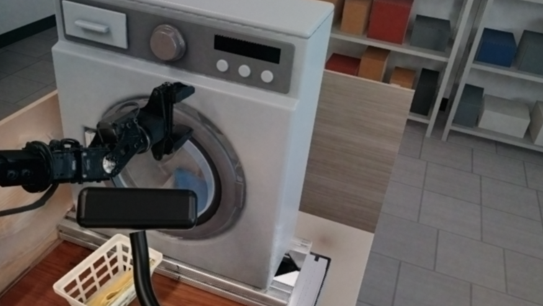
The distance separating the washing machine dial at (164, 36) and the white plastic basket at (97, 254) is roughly 399 mm.
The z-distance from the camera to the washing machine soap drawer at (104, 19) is 681 mm.
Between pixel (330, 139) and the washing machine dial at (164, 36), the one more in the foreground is the washing machine dial at (164, 36).
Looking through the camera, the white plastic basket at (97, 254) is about 829 mm away.
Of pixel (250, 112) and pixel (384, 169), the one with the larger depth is pixel (384, 169).
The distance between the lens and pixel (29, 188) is 465 mm.
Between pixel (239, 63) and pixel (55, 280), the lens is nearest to pixel (239, 63).
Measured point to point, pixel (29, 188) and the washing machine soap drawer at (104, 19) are 305 mm apart.
